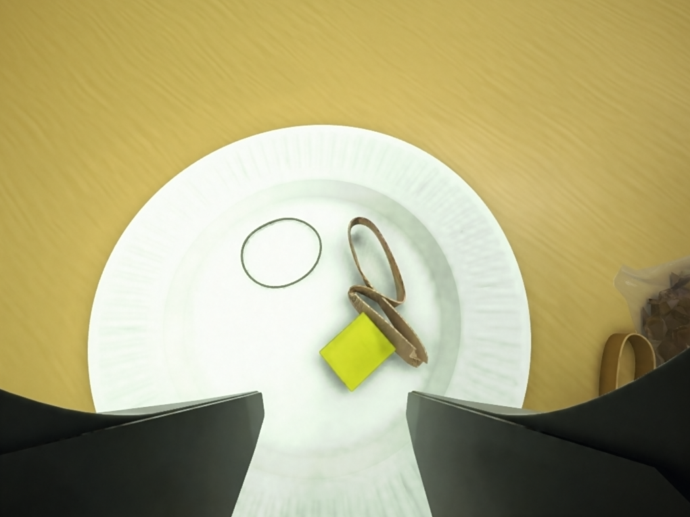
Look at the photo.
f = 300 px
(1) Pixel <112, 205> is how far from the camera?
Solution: 192 millimetres
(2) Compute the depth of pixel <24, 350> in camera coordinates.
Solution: 169 millimetres
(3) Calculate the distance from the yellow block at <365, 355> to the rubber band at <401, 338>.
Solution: 21 millimetres
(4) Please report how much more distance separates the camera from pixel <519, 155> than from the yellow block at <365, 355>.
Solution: 48 millimetres
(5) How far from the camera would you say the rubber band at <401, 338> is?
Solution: 157 millimetres
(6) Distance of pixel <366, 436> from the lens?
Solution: 158 millimetres
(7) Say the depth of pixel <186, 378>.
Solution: 161 millimetres
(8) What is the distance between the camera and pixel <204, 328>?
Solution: 172 millimetres
